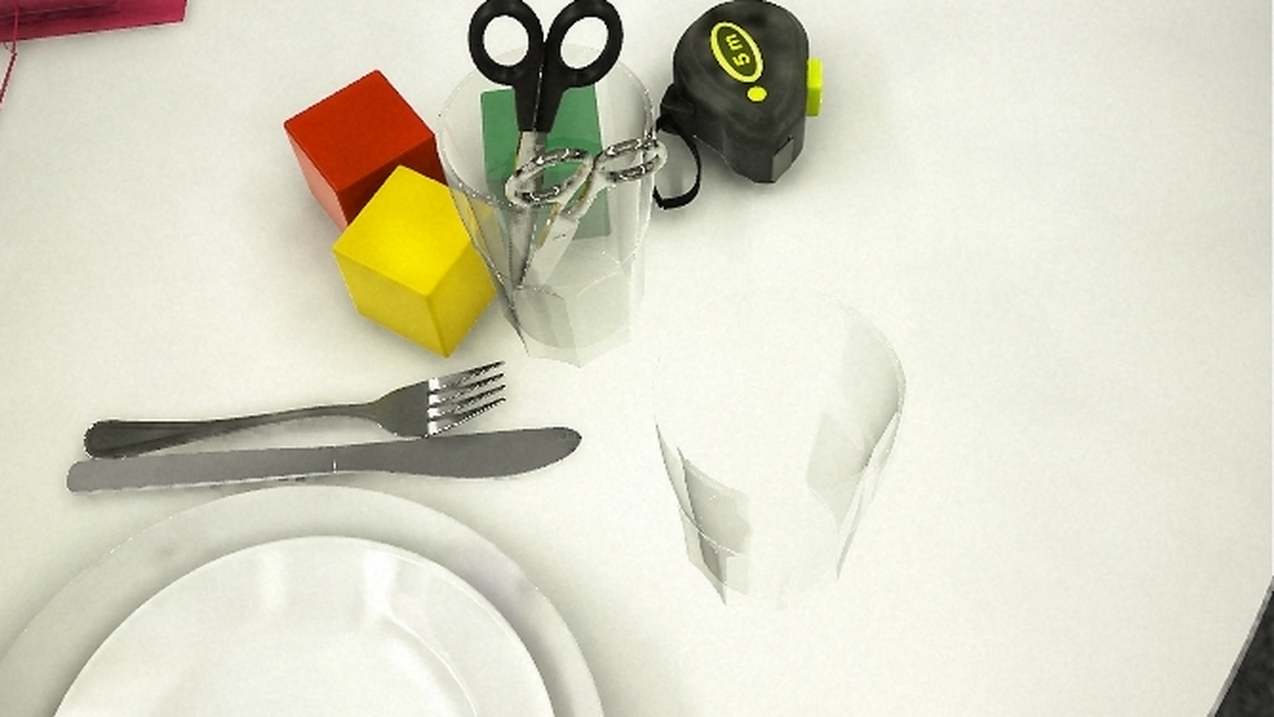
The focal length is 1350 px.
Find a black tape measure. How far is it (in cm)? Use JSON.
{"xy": [739, 115], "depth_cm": 58.0}
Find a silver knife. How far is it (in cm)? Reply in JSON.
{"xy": [481, 458], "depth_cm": 54.8}
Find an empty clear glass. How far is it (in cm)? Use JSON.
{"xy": [769, 473], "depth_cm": 52.3}
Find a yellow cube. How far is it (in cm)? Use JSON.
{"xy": [426, 266], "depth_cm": 53.9}
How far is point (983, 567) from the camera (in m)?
0.505
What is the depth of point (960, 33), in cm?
63.1
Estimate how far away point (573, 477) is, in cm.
54.2
